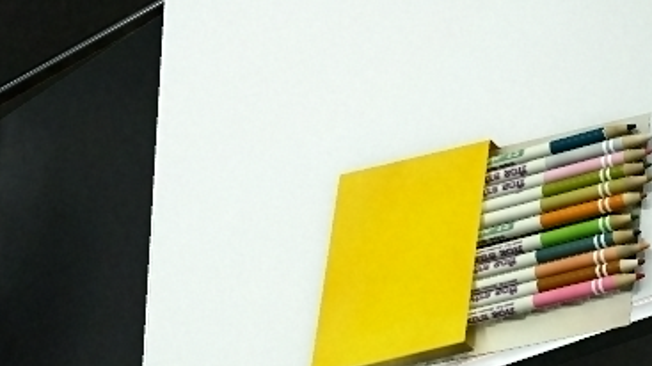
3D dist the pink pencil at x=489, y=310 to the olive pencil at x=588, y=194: 0.07 m
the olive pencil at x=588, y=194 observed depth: 1.64 m
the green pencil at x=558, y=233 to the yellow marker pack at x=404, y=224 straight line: 0.10 m
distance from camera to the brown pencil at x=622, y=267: 1.60 m
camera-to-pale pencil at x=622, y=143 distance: 1.64 m
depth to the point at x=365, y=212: 1.72 m
